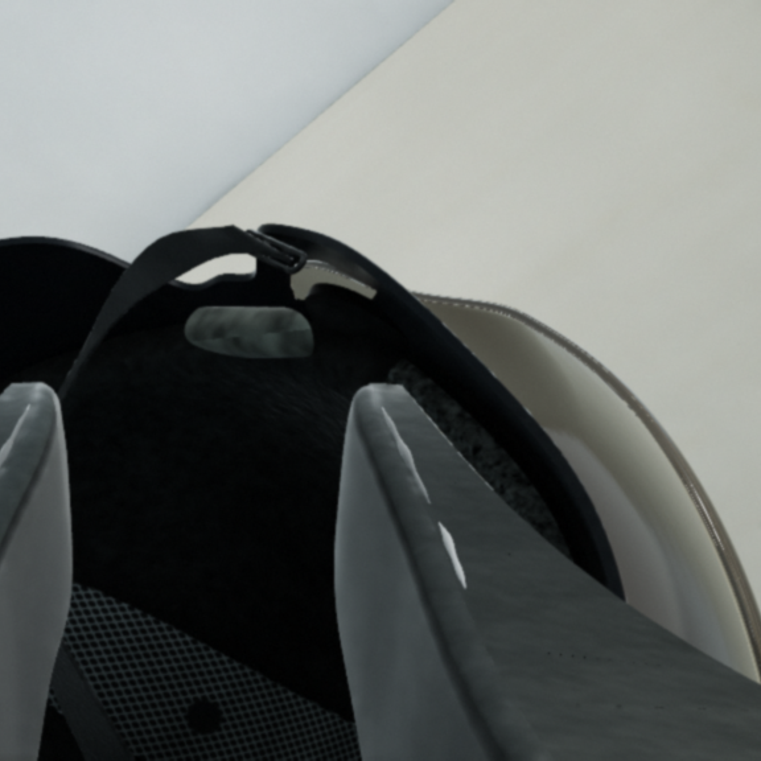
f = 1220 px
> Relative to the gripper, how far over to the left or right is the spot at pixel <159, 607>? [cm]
left: 1.9cm
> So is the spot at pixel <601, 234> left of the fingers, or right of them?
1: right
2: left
1
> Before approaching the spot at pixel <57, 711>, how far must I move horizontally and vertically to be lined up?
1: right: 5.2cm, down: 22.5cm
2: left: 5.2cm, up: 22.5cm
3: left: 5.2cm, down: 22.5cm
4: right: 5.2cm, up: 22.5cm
3
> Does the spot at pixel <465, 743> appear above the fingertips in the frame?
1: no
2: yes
1
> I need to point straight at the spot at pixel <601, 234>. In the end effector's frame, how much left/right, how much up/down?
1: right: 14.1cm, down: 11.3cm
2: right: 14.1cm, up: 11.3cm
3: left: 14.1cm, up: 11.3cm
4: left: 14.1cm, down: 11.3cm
1
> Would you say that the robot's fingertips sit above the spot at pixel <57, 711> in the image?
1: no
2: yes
2
